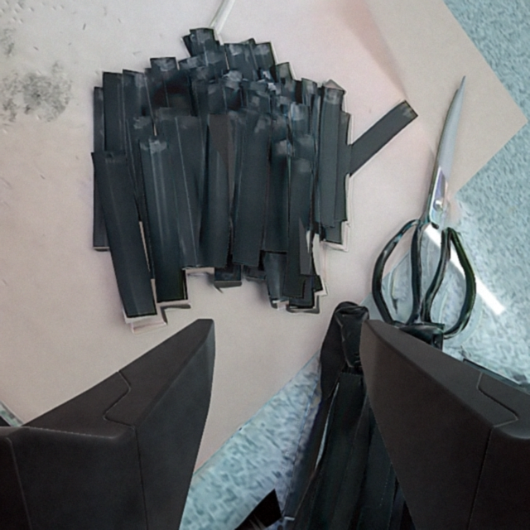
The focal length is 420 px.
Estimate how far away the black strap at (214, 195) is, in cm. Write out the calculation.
True span ≈ 2.0 cm
Endpoints: (203, 195), (229, 197)
Span in pixels = √((229 − 203)² + (197 − 195)²) = 26 px
Depth = focal length × true span / span in pixels = 420 × 2.0 / 26 = 32.3 cm
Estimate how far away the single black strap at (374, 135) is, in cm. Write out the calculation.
True span ≈ 2.0 cm
Endpoints: (369, 129), (384, 145)
Span in pixels = √((384 − 369)² + (145 − 129)²) = 22 px
Depth = focal length × true span / span in pixels = 420 × 2.0 / 22 = 38.2 cm
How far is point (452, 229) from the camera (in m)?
0.371
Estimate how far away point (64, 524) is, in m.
0.040
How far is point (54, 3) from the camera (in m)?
0.319
